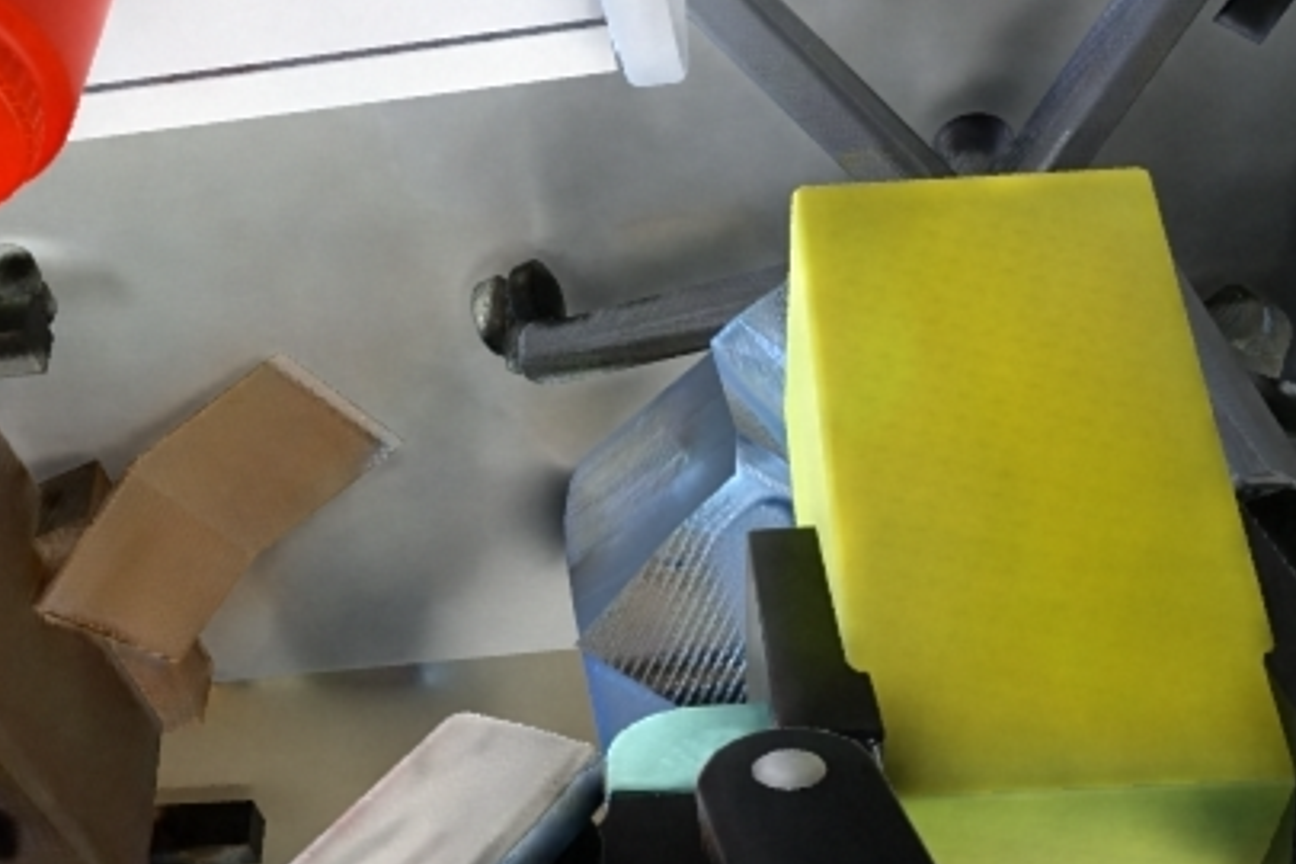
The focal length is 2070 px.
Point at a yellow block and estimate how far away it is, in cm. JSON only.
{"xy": [1102, 568], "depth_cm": 14.8}
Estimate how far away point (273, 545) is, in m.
1.78
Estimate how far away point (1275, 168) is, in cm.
144.4
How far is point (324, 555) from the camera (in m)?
1.79
